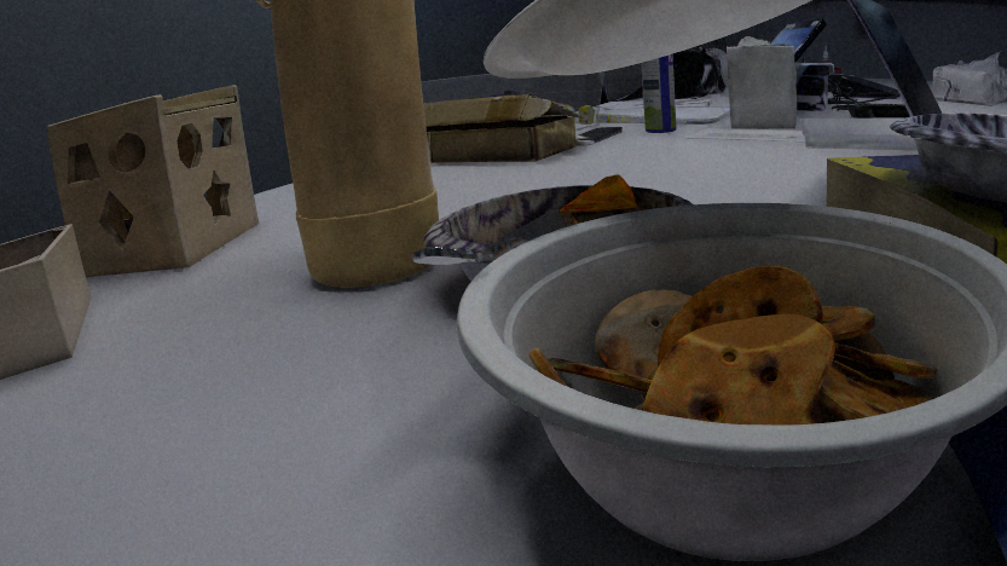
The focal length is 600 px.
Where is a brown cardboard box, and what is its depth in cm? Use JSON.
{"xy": [455, 140], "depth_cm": 79.9}
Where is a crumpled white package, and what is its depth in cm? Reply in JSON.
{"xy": [945, 84], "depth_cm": 141.5}
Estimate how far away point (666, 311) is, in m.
0.209
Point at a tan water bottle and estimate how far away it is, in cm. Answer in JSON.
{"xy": [363, 70], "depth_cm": 31.2}
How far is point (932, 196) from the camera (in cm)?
27.4
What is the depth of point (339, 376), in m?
0.242
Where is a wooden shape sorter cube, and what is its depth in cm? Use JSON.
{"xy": [160, 149], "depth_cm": 39.1}
